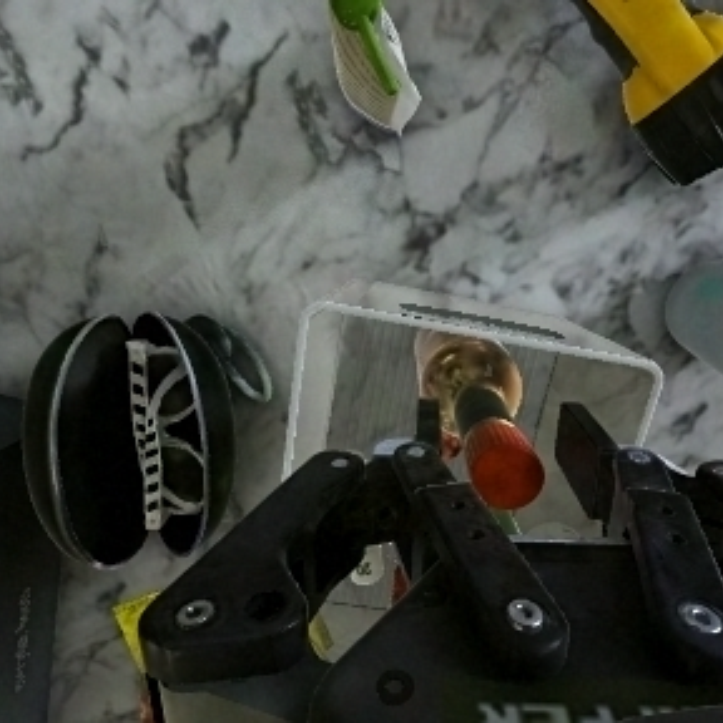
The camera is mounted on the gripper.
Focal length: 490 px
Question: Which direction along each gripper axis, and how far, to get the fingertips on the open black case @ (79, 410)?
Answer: 0.237 meters left, then 0.047 meters down, then 0.127 meters forward

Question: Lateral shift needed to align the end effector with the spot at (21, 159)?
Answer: 0.260 meters left

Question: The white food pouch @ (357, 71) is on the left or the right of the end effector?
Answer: left

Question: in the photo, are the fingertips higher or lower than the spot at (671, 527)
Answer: higher

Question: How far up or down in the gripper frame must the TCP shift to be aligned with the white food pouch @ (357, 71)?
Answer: 0.131 meters up

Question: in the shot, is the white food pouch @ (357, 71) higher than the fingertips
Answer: yes

